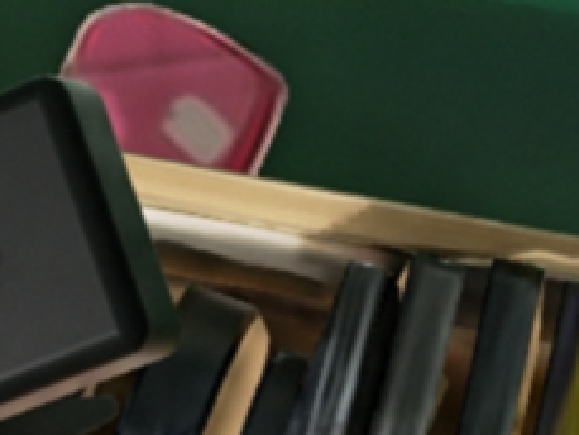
**Distance between the spot at (317, 236) and the spot at (395, 398) please
A: 0.021 metres
B: 0.045 metres**
B

**What's the camera's distance to the spot at (388, 312)?
A: 0.992 metres
B: 0.542 metres
C: 0.296 metres**
A

**Length of the straight line joining the spot at (388, 312) and the spot at (557, 251)?
A: 0.178 metres
B: 0.083 metres
C: 0.038 metres
D: 0.018 metres**
C

**Between the spot at (529, 337) and the spot at (527, 274), how far is it? (in m)**
0.012 metres.

